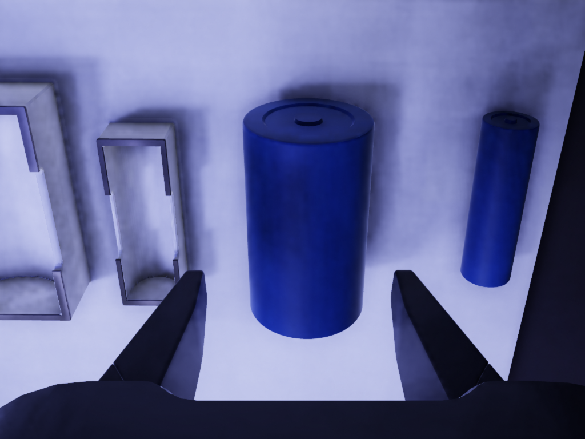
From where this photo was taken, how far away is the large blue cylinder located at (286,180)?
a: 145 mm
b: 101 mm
a: 145 mm
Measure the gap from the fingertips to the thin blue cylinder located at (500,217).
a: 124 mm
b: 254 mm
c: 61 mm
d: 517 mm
c: 61 mm
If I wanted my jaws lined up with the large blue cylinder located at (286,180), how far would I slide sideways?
3 mm to the left
